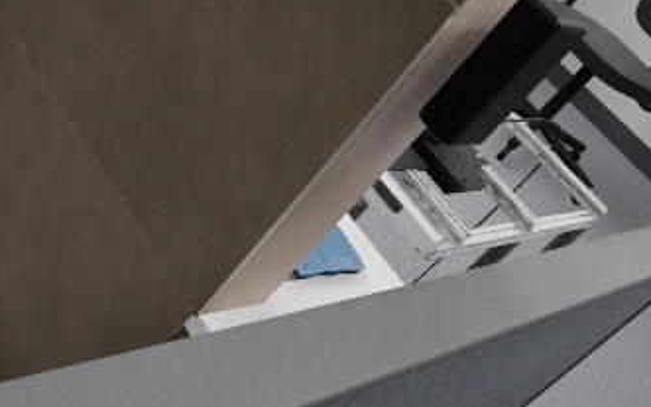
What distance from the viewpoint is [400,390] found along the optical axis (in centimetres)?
49.5

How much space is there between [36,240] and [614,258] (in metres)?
0.48

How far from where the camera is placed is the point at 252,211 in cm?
65.0

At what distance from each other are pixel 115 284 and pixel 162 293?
5.5 centimetres

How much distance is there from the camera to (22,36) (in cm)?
79.4

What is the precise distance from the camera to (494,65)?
56.3 cm

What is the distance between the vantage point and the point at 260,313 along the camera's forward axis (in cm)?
74.0

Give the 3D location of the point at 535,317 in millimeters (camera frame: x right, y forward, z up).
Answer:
(124, 575, -67)

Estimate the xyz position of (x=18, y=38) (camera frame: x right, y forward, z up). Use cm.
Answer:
(-27.8, 79.8, 15.0)

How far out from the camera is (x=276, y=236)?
66.2 centimetres

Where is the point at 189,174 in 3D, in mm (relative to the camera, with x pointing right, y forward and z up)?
(-103, 684, 22)

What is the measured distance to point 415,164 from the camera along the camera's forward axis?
1128mm

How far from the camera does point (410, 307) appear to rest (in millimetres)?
491

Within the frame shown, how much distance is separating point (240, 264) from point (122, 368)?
33.0 centimetres

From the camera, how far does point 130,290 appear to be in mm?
728
